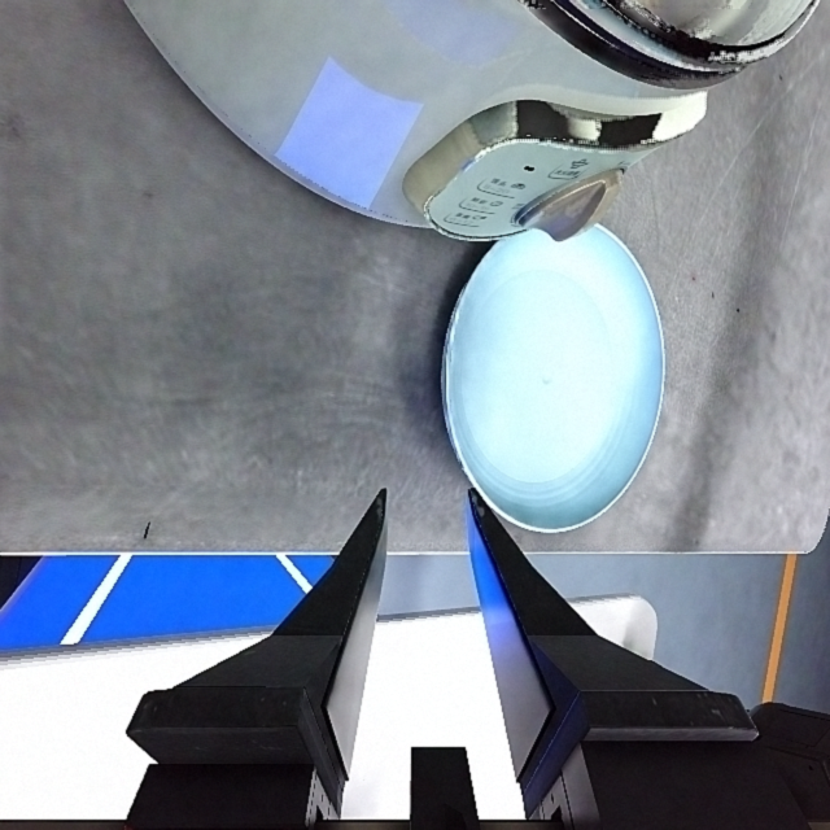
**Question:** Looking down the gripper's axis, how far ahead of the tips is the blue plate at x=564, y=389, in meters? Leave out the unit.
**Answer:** 0.145

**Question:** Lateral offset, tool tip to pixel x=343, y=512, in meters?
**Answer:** 0.042 left

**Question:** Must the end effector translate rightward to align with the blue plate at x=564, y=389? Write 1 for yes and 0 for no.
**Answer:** 1

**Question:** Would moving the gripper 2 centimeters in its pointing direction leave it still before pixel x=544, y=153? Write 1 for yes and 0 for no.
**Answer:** 1

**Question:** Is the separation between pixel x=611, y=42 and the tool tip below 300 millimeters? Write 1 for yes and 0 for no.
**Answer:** 1

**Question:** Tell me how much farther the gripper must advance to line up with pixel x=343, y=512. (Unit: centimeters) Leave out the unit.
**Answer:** 4.7

